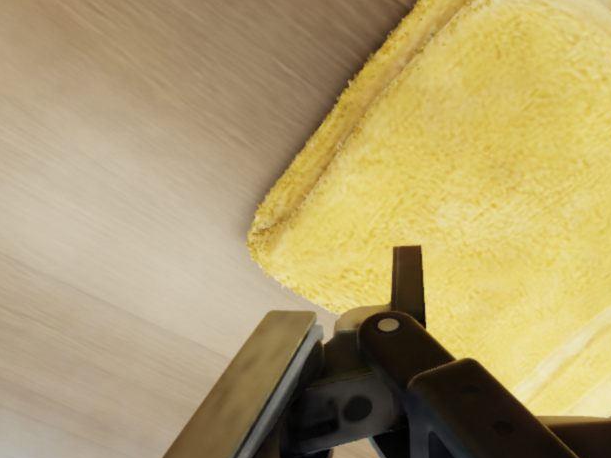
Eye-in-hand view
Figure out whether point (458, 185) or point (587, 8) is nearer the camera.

point (587, 8)

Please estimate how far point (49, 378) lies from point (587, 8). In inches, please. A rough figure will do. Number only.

12

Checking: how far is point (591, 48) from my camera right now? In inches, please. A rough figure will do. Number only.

6

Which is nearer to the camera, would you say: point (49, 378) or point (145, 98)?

point (145, 98)

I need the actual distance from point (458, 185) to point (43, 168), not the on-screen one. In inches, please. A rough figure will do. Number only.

6

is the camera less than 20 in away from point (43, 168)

yes

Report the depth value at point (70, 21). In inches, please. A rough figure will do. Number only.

9

